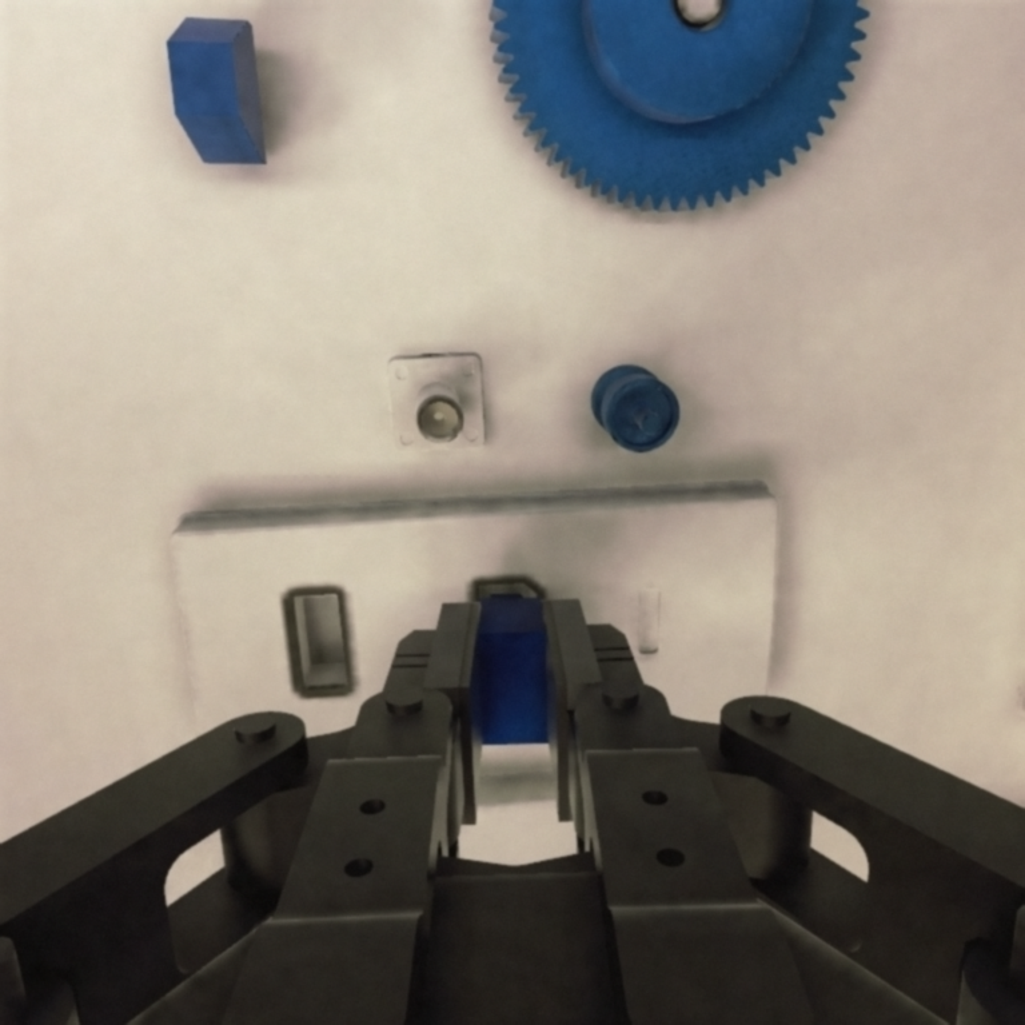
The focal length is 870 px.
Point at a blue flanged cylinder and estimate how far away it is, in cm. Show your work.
Location: (651, 418)
Endpoints: (609, 433), (661, 381)
Apparent size = sqrt((661 - 609)^2 + (433 - 381)^2) = 74 px
Physical size ≈ 1.3 cm
Distance from the camera = focal length * physical size / apparent size = 870 * 1.3 / 74 = 15.3 cm
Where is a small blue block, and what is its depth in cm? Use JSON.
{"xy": [218, 46], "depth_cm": 12.1}
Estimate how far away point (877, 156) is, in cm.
15.9
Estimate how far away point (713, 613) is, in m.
0.175
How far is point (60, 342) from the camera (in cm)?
15.6
